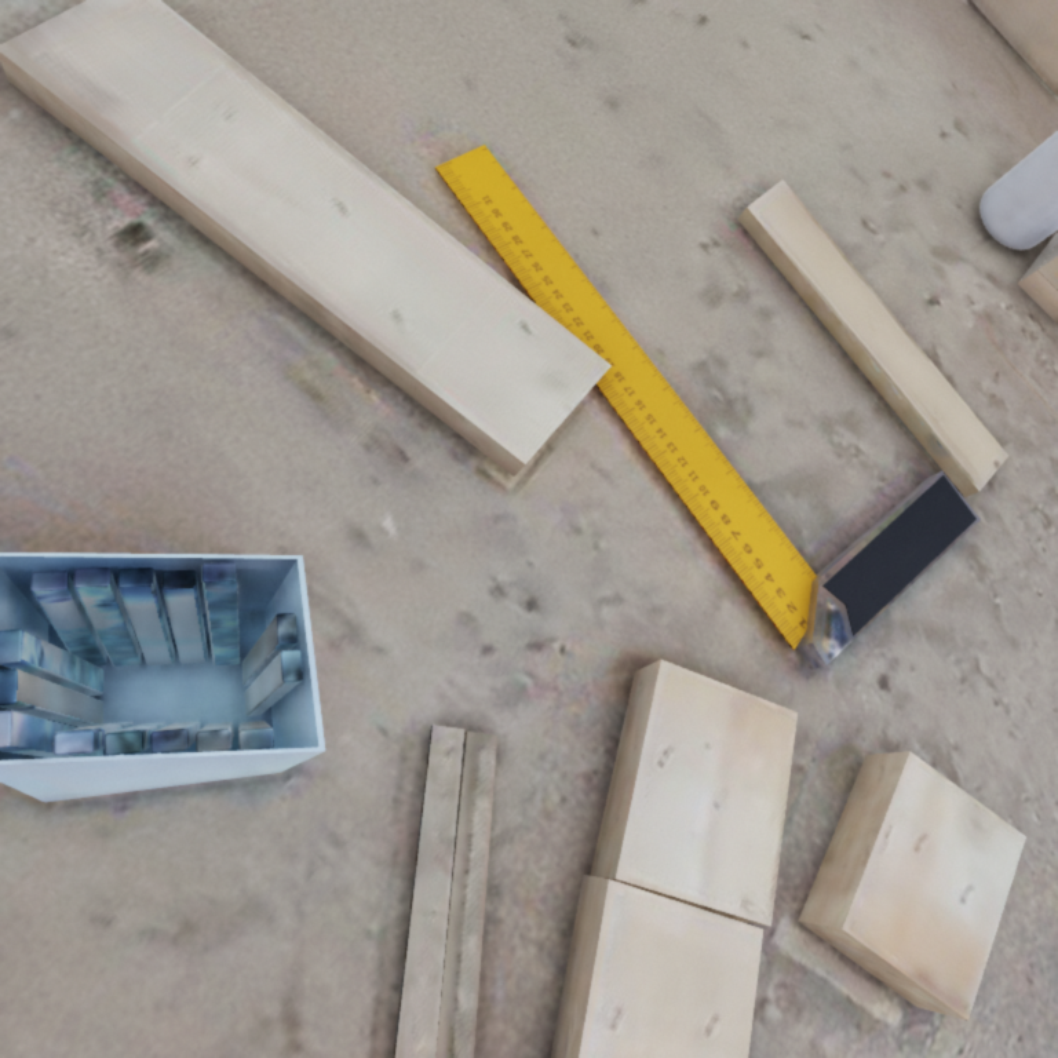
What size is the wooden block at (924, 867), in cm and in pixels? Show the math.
Actual span: about 10.2 cm
Endpoints: (879, 979), (958, 786)
Apparent span = sqrt((958 - 879)^2 + (979 - 786)^2) = 209 px
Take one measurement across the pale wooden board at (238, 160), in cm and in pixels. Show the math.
Actual span: about 32.2 cm
Endpoints: (54, 16), (565, 417)
Apparent span = sqrt((565 - 54)^2 + (417 - 16)^2) = 650 px
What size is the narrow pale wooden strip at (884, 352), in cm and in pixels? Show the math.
Actual span: about 23.1 cm
Endpoints: (759, 197), (988, 479)
Apparent span = sqrt((988 - 759)^2 + (479 - 197)^2) = 363 px
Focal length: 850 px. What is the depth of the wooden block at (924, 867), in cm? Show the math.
Distance = focal length * actual span / apparent span = 850 * 10.2 / 209 = 41.5 cm
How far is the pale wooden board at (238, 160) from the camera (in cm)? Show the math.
Distance = focal length * actual span / apparent span = 850 * 32.2 / 650 = 42.1 cm
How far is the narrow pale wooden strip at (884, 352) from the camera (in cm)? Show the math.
Distance = focal length * actual span / apparent span = 850 * 23.1 / 363 = 54.1 cm
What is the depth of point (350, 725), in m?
0.384
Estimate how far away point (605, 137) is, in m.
0.543
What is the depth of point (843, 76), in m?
0.633
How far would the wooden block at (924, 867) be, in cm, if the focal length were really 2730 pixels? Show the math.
Distance = focal length * actual span / apparent span = 2730 * 10.2 / 209 = 133.2 cm
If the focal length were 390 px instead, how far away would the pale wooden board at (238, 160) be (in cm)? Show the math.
Distance = focal length * actual span / apparent span = 390 * 32.2 / 650 = 19.3 cm
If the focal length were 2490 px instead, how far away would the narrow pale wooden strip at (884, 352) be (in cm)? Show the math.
Distance = focal length * actual span / apparent span = 2490 * 23.1 / 363 = 158.5 cm
